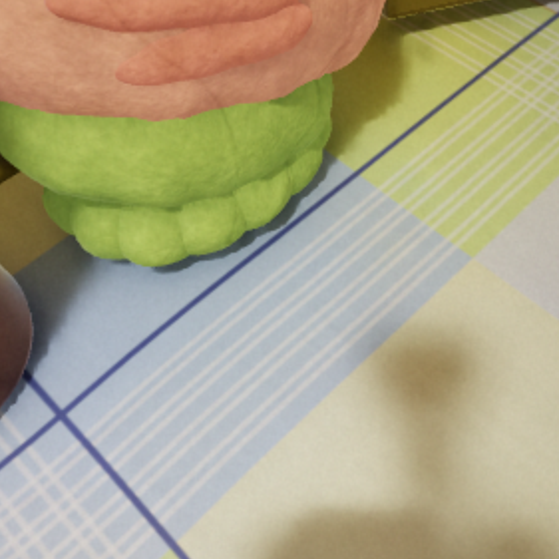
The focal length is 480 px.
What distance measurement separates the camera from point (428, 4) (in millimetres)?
307

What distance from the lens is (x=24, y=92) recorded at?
18.5 centimetres

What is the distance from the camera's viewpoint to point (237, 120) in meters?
0.202

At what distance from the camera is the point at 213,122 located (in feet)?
0.650

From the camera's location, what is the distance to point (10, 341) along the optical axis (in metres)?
0.205
